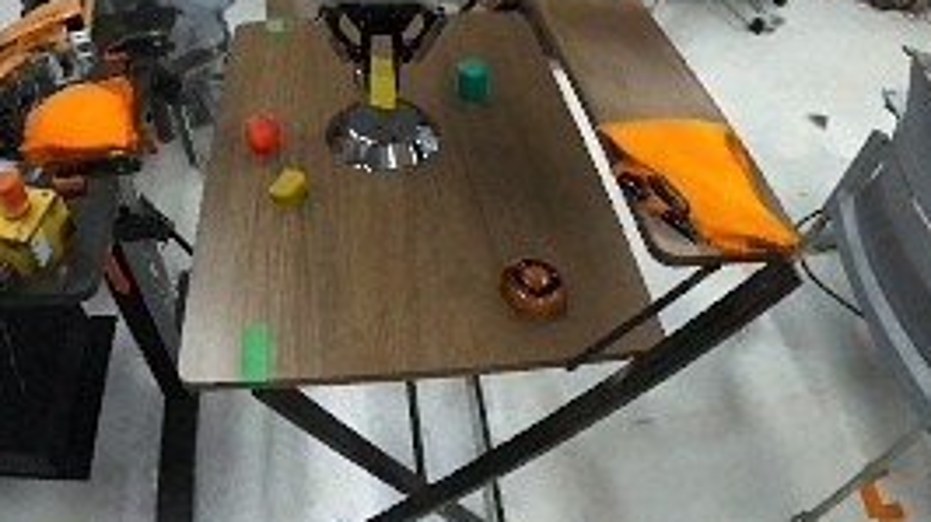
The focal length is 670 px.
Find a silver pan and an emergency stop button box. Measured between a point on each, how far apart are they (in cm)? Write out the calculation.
Silver pan: pixel (376, 131), depth ≈ 75.8 cm
Emergency stop button box: pixel (22, 211), depth ≈ 60.9 cm
Offset across the image ≈ 36.7 cm
Depth offset = 75.8 - 60.9 = 14.9 cm
Distance = √(offset across the image² + depth offset²) = √(36.7² + 14.9²) = 39.6 cm
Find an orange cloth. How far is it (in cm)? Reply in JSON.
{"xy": [694, 180], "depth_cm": 51.0}
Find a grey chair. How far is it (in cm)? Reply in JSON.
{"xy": [915, 285], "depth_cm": 84.7}
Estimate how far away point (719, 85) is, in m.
2.145
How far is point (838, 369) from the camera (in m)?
1.347
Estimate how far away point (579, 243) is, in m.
0.673
